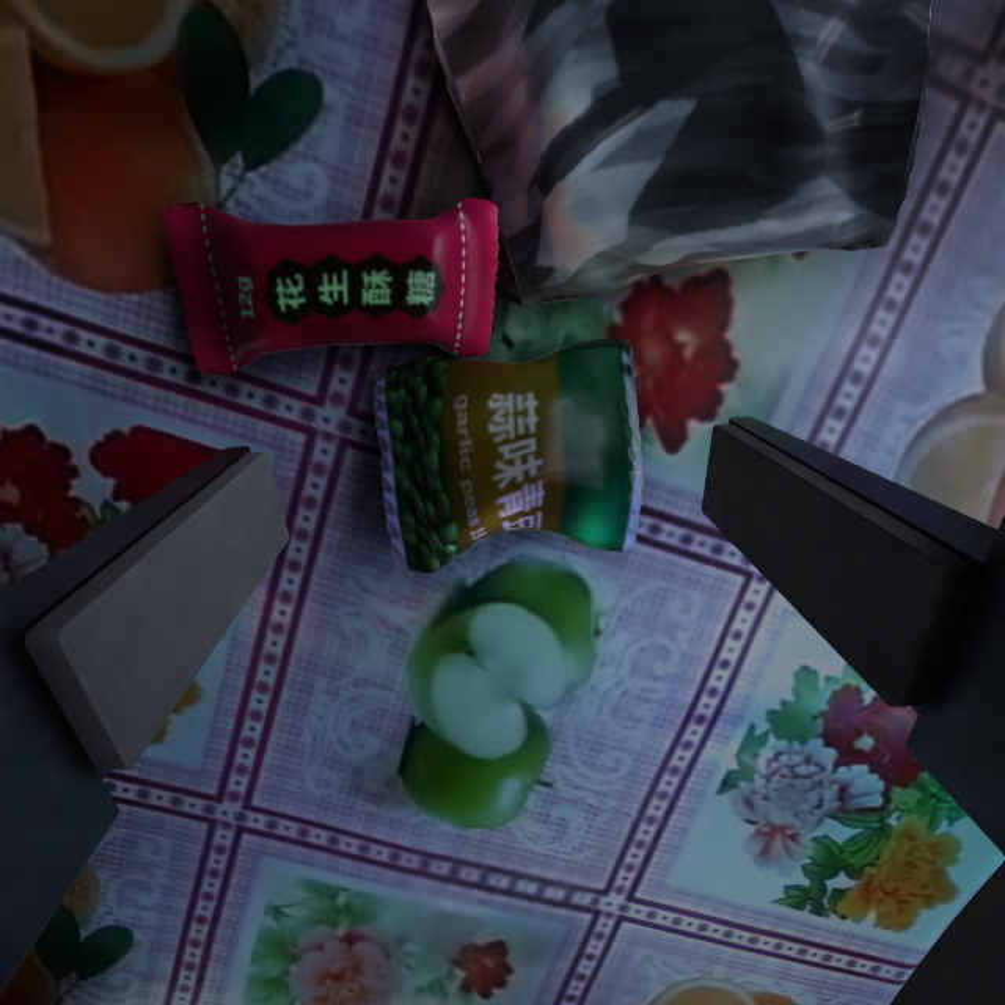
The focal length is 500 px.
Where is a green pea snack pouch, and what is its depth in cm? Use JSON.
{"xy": [471, 423], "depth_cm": 10.8}
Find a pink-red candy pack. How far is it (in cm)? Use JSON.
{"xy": [267, 308], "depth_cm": 10.6}
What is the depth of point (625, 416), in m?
0.117
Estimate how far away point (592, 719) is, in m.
0.147
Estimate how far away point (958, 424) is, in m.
0.131
